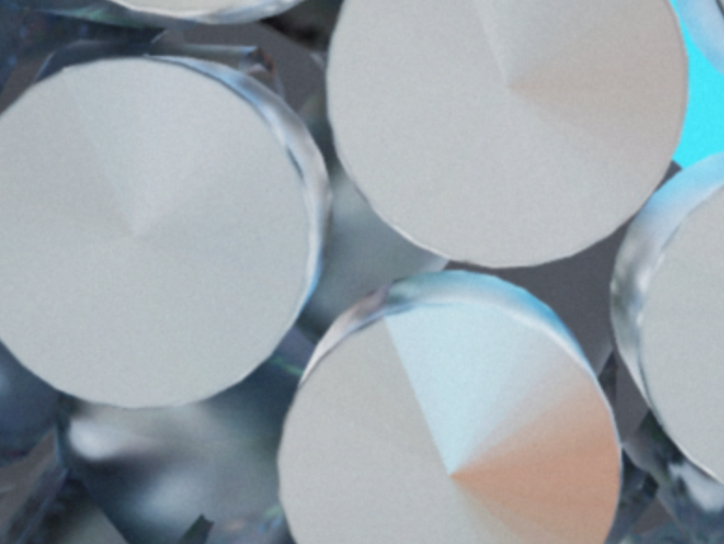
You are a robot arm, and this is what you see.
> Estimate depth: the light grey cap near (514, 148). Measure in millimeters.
Roughly 96 millimeters from the viewpoint.
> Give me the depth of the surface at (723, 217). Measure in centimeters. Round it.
The depth is 10 centimeters.
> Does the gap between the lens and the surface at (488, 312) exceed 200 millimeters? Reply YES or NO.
NO
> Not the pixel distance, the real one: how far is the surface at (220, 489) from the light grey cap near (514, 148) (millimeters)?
Straight line: 47 millimeters.
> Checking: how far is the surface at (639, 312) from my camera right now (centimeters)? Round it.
Close to 10 centimeters.
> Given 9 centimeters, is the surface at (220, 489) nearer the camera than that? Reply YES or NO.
NO
